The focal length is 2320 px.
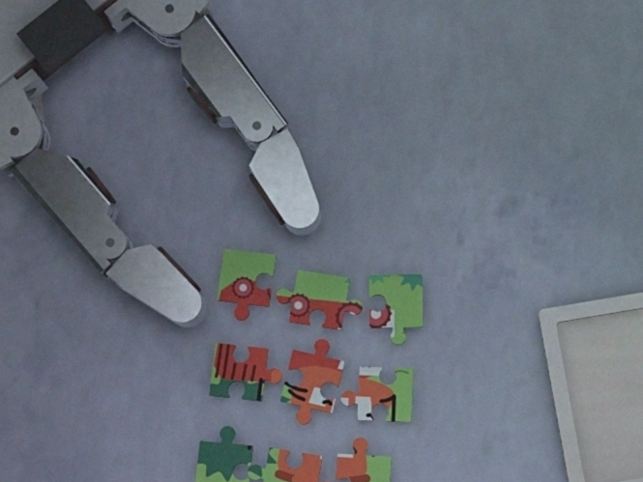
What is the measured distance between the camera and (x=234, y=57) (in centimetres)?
125.3

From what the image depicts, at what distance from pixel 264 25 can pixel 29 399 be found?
0.820 feet

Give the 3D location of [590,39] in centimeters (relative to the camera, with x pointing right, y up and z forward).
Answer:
(15.1, 11.3, 130.0)

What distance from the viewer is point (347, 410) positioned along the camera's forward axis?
127.0 centimetres

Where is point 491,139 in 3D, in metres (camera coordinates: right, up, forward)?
(0.095, 0.057, 1.294)

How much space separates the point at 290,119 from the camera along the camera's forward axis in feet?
4.28

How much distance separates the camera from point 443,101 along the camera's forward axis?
1300 mm

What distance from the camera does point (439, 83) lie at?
1302mm

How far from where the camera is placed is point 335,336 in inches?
50.36

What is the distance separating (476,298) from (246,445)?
15.0 centimetres

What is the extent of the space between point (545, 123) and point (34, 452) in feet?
1.11

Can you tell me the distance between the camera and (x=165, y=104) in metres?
1.31

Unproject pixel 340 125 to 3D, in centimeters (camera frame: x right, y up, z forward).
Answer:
(1.1, 6.5, 130.2)

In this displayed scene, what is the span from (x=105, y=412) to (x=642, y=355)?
0.971 feet

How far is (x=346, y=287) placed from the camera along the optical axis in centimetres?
128.1

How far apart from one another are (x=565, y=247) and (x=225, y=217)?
0.19m

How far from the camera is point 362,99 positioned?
130.4cm
